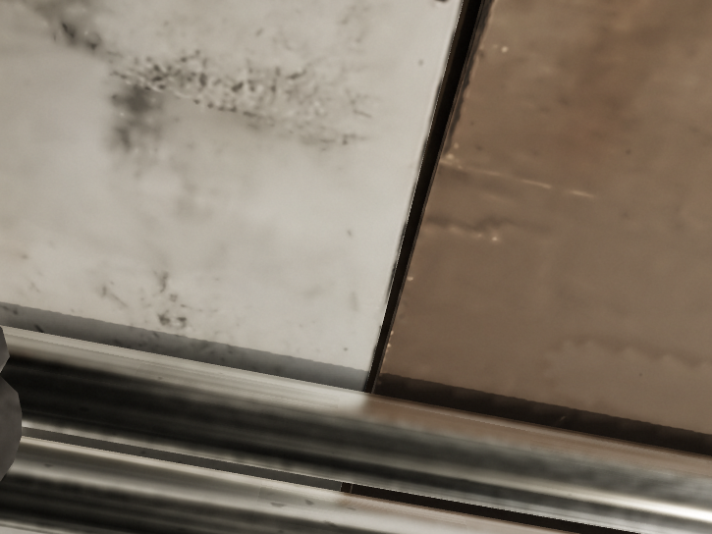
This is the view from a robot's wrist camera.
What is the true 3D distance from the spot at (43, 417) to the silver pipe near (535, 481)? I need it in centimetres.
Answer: That's roughly 27.6 centimeters.
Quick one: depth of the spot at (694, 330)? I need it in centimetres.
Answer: The depth is 39.5 centimeters.
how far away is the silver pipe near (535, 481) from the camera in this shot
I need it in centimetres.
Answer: Roughly 37.3 centimeters.
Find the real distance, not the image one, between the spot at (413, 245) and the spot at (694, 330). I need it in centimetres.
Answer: About 17.9 centimeters.
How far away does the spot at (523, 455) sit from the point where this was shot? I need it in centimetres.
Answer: About 37.6 centimeters.
